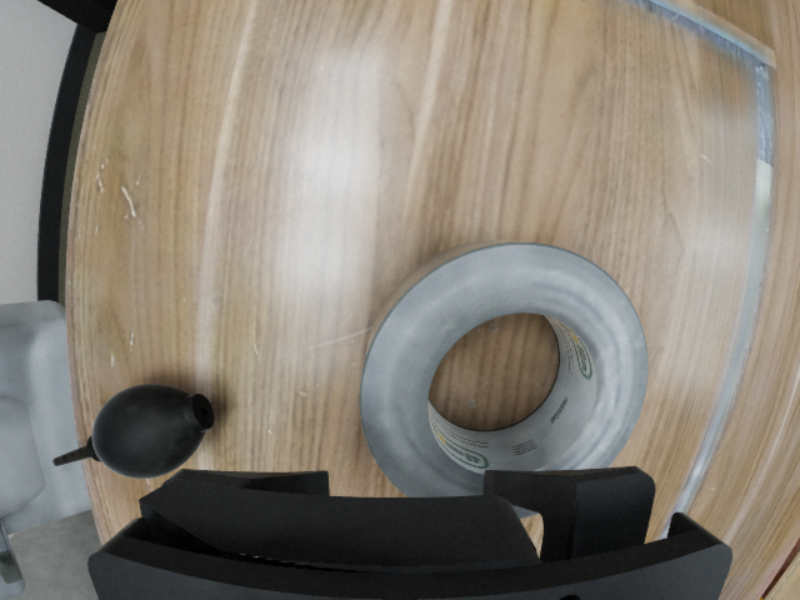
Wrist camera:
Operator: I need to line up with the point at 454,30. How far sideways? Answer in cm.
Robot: The lateral offset of the point at 454,30 from the gripper fingertips is 2.7cm right.
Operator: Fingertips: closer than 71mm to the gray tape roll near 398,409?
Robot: yes
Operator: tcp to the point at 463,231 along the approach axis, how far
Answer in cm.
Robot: The axial distance from the jaws to the point at 463,231 is 6.7cm.
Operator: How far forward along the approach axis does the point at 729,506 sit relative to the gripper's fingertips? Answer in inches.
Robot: Only counting the approach direction, the point at 729,506 is forward of the fingertip plane by 4.3in.
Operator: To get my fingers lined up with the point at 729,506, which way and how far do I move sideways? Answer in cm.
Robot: Lining my fingers up with the point at 729,506 takes a sideways move of 28.6cm right.
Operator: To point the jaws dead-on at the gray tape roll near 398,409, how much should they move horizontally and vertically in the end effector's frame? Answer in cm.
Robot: To center the gray tape roll near 398,409 on the tool axis, the gripper moves 0.3cm left and 2.3cm up.
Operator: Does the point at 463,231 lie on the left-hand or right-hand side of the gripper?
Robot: Measured against the claw, the point at 463,231 lies right.
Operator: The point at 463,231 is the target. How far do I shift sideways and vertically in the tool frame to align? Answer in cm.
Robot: The in-plane displacement from the gripper axis to the point at 463,231 amounts to 3.0cm right and 10.6cm up.
